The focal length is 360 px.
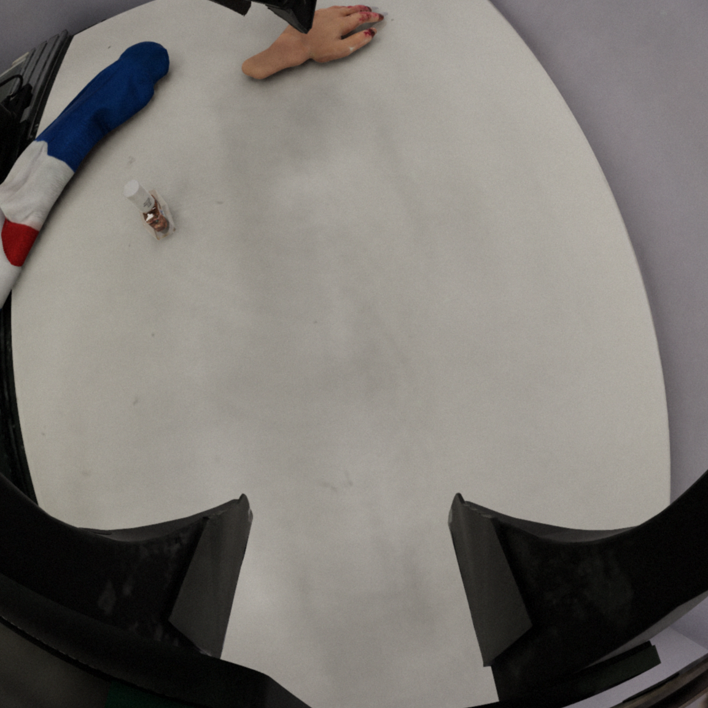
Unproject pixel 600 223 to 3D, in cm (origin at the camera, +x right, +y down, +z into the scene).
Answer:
(28.0, -15.2, 32.1)

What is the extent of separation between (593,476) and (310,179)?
0.397 meters

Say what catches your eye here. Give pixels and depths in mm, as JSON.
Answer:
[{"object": "clear container", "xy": [155, 220], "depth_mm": 250}, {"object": "white cylinder", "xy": [136, 192], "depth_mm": 216}]

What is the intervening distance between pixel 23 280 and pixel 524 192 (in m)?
0.541

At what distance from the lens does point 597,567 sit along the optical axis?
1.73 inches

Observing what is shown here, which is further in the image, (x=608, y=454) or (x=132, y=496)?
(x=608, y=454)

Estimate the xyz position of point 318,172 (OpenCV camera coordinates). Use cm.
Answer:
(-3.2, -16.7, 29.8)

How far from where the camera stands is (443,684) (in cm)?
25.5

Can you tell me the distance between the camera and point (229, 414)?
270 millimetres

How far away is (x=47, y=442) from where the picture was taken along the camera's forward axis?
0.251 meters

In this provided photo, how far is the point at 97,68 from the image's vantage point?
297 mm

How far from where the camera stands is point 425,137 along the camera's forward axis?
31.1 centimetres

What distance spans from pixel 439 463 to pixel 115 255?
1.138ft

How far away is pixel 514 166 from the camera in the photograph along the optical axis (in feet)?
1.040

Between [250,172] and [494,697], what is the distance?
62.6 centimetres

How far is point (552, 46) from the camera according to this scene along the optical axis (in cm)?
31.2

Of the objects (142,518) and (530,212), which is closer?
(142,518)
